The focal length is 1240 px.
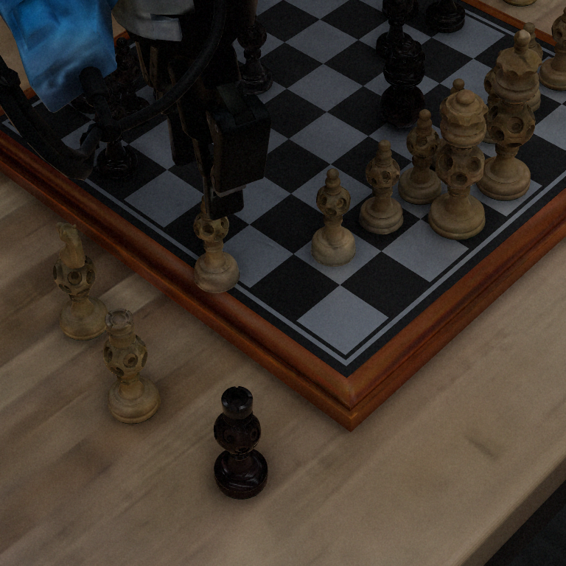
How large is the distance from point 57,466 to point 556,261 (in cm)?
34.5

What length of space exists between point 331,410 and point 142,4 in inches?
10.37

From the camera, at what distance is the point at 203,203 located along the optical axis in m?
0.73

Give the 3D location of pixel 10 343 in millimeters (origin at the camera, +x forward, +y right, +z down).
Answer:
(770, -169, 37)

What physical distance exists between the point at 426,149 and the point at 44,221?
263mm

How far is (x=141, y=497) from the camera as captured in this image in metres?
0.69

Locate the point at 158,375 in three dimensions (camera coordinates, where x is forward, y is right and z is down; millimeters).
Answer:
(750, -75, 56)

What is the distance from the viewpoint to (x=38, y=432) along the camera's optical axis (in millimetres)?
723

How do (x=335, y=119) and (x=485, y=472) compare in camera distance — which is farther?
(x=335, y=119)

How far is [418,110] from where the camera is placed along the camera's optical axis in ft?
2.79

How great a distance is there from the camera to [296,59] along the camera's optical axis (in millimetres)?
925

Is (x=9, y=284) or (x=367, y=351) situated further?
(x=9, y=284)

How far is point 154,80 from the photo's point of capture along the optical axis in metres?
0.68

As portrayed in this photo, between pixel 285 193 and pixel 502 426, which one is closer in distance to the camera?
pixel 502 426

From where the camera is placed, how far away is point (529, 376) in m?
0.74

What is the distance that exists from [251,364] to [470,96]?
0.21 metres

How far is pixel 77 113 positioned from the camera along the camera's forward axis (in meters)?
0.89
